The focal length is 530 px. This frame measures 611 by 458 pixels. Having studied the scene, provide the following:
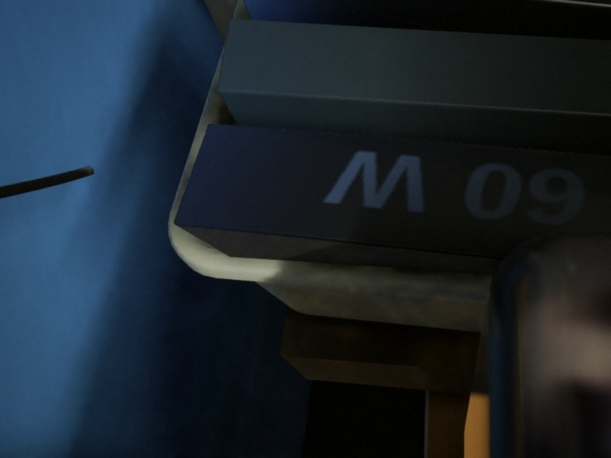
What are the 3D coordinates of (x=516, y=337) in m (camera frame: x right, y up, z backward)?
(0.040, -0.020, -0.101)

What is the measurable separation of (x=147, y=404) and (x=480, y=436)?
52.2 cm

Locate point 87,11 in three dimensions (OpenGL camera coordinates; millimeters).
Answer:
(-197, 197, -478)

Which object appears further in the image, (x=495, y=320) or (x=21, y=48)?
(x=21, y=48)

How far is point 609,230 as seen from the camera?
0.522ft

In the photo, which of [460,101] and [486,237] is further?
[460,101]

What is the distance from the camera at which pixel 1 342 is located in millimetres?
390

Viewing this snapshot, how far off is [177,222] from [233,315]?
0.656m

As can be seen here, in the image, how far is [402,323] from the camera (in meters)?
0.273

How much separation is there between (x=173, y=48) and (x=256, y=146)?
1.657 ft

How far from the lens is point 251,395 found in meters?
0.886

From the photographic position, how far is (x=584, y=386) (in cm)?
8.9

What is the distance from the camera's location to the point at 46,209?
431mm

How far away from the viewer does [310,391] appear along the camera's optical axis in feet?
4.154

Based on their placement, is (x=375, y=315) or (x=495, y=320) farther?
(x=375, y=315)

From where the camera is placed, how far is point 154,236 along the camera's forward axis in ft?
1.937

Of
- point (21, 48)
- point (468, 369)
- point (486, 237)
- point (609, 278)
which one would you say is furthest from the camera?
point (21, 48)

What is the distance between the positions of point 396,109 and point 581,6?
0.251 feet

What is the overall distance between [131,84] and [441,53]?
1.403 feet

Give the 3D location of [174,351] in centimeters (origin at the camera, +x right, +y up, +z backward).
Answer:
(-15.8, -14.8, -63.7)

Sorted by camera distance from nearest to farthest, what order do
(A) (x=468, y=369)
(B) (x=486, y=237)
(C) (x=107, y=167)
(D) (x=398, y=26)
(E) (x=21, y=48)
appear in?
(B) (x=486, y=237) < (D) (x=398, y=26) < (A) (x=468, y=369) < (E) (x=21, y=48) < (C) (x=107, y=167)

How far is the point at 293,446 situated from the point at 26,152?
913 millimetres

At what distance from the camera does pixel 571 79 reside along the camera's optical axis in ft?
0.602
